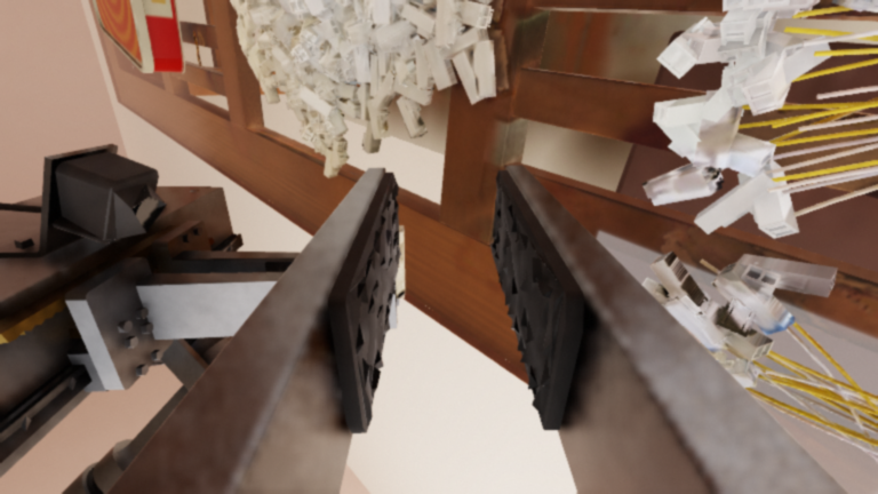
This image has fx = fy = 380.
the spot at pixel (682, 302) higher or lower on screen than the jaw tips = lower
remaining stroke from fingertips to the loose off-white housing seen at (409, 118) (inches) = 7.4
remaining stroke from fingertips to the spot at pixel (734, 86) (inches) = 2.2
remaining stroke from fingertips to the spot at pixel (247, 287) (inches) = 1.1
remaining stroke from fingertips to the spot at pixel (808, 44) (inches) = 1.9
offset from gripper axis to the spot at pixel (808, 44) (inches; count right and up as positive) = (4.5, 1.5)
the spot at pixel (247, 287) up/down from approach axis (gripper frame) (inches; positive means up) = -1.5
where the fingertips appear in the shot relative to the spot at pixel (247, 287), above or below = above
